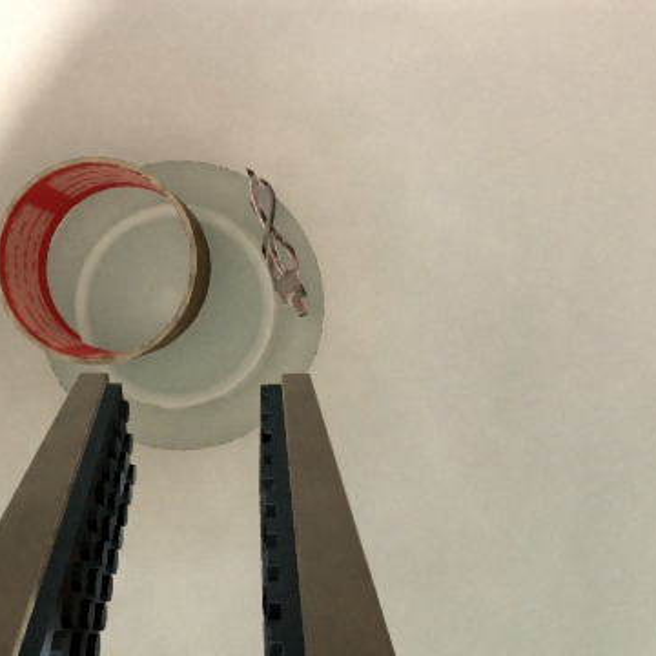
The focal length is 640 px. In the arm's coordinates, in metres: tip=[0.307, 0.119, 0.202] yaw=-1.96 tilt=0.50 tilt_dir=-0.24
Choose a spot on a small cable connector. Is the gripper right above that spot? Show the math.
Small cable connector: at (287, 290)
Spot straight below the gripper: (263, 353)
Error right in the picture: about 0.011 m
Error up in the picture: about 0.028 m
Picture right, in the arm's axes = (cos(yaw), sin(yaw)) = (cos(-1.96), sin(-1.96)) = (-0.379, -0.925)
Picture up, in the arm's axes = (-sin(yaw), cos(yaw)) = (0.925, -0.379)
Move = error right * picture right + error up * picture up = 0.011 * (-0.379, -0.925) + 0.028 * (0.925, -0.379) = (0.022, -0.021) m
Goal = tip + move = (0.307, 0.119) + (0.022, -0.021) = (0.329, 0.098) m
Length of the move = sqrt(0.022^2 + (-0.021)^2) = 0.030 m
Lined up (within 0.02 m)? 0.030 >= 0.02, so no
